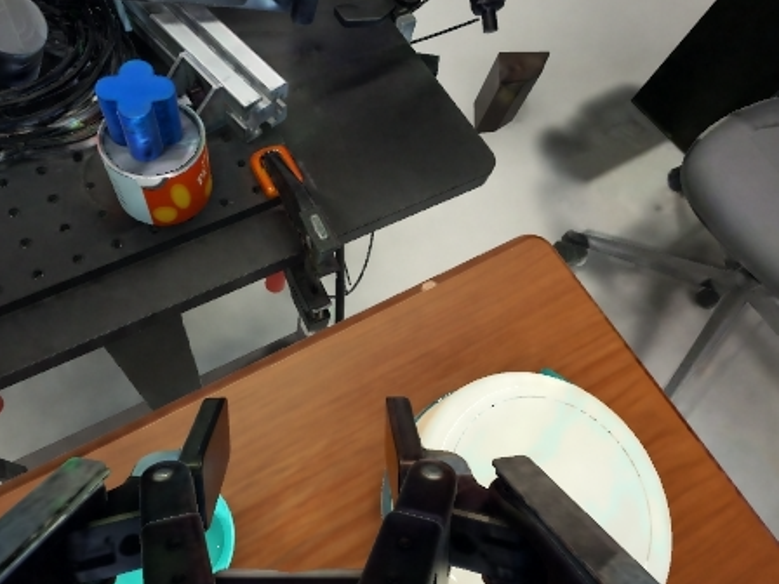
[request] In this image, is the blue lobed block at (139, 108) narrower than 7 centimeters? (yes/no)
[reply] yes
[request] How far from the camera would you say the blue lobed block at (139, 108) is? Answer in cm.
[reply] 31.4
